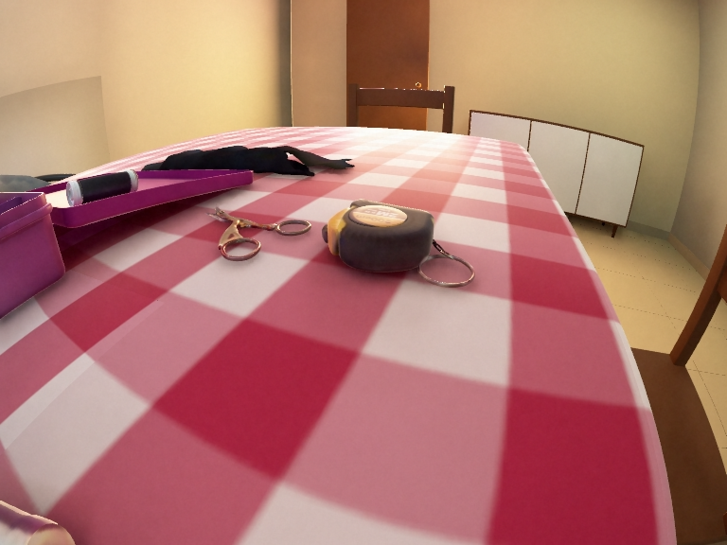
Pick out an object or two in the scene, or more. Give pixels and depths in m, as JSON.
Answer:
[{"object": "black fabric", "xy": [274, 163], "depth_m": 0.304}, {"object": "gold scissors", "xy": [232, 231], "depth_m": 0.173}, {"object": "purple sewing box", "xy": [27, 217], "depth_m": 0.101}]

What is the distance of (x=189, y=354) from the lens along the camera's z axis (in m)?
0.093

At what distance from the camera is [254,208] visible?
0.218m

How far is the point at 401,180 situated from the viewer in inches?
11.32

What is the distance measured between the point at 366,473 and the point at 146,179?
1.318 ft

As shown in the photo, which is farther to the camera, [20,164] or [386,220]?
[20,164]

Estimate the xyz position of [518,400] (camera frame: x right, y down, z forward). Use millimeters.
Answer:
(42, 35, 79)

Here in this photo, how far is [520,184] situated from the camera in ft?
0.975

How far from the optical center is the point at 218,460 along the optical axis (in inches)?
2.48

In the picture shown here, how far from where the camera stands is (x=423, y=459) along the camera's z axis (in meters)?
0.066

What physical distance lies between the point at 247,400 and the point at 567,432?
84 mm

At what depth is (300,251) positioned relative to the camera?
0.158 meters

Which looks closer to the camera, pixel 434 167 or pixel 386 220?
pixel 386 220

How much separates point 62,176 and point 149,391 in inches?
53.22

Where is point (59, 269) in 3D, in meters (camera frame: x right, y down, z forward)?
(-0.163, -0.002, 0.127)

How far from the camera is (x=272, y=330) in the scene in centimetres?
10.6

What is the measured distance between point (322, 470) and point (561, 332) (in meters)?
0.091

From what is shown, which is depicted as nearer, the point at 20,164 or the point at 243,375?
the point at 243,375
